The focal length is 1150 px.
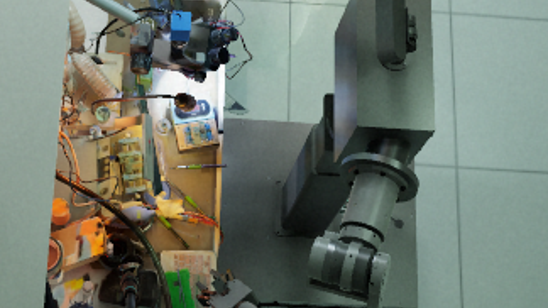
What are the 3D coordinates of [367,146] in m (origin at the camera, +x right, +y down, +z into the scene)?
(0.197, -0.016, 2.419)

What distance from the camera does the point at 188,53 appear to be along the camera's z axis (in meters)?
2.879

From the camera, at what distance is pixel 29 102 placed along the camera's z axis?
2328 mm

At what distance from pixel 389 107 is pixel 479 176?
5.933 ft

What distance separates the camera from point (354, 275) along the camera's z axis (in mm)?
2261

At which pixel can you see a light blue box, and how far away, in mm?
(185, 134), 3119 mm

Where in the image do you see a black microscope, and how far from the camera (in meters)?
(183, 55), 2.876 meters

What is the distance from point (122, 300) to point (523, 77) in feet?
6.306

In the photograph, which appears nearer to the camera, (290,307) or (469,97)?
(290,307)

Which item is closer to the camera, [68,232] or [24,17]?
[24,17]

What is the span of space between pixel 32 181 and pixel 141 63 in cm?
69.3

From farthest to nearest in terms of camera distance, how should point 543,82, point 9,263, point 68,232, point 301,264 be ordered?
point 543,82, point 301,264, point 68,232, point 9,263

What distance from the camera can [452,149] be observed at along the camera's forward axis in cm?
410.4

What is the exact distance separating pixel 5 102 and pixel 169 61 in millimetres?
700

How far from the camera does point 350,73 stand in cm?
243.2

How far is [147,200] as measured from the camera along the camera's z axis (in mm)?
3087

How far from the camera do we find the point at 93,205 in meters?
3.037

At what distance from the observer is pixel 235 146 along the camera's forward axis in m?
3.558

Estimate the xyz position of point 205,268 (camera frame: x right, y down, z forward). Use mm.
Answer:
(-182, 303, 3055)
